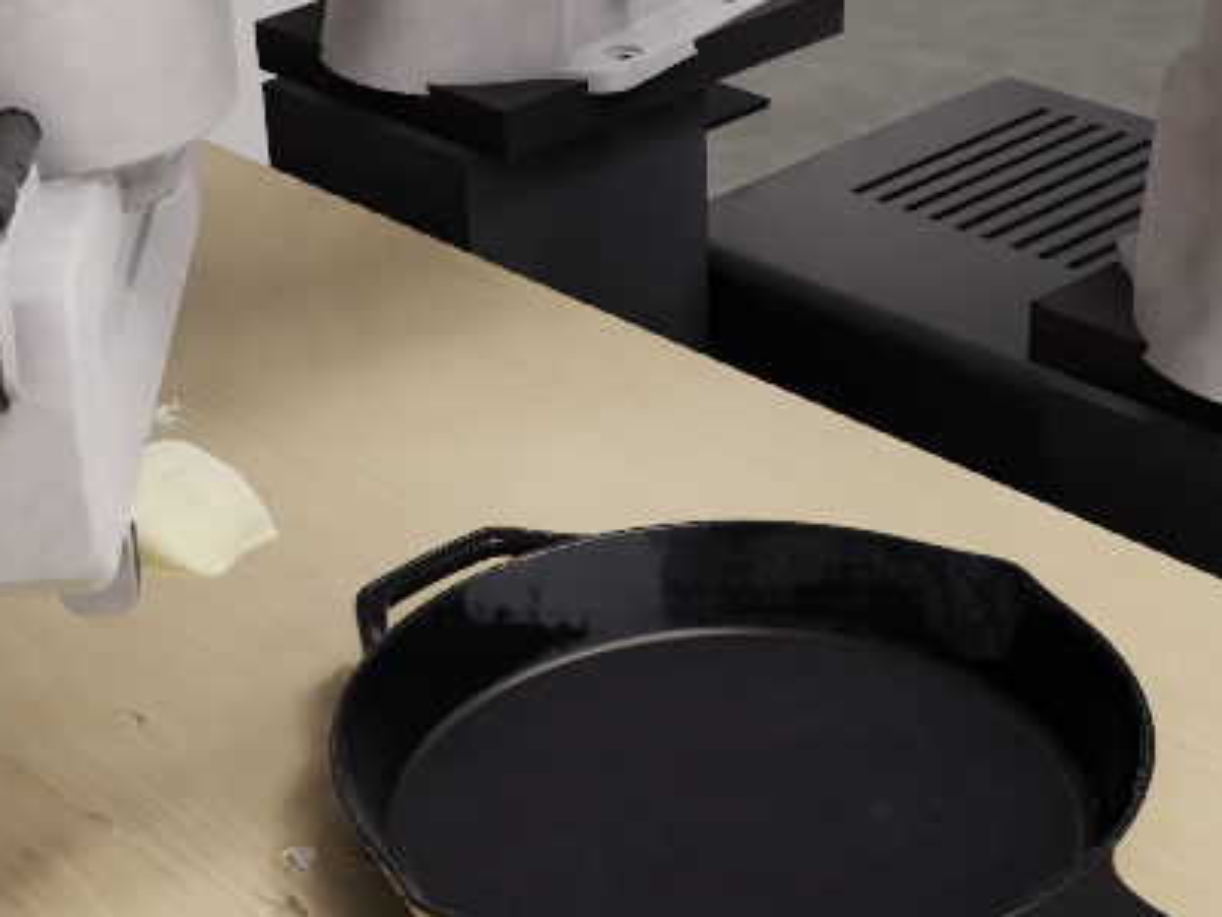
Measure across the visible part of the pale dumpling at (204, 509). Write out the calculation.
Actual span ~ 3.1 cm
Edges: (195, 578), (212, 457)
Apparent span = sqrt((212 - 195)**2 + (578 - 457)**2) = 122 px
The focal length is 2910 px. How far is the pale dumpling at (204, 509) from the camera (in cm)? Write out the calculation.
Distance from the camera = focal length * actual span / apparent span = 2910 * 3.1 / 122 = 73.9 cm
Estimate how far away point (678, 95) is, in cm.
125.6
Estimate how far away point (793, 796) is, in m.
0.78
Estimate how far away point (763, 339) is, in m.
1.32
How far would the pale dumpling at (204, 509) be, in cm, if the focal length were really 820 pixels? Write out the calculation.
Distance from the camera = focal length * actual span / apparent span = 820 * 3.1 / 122 = 20.8 cm
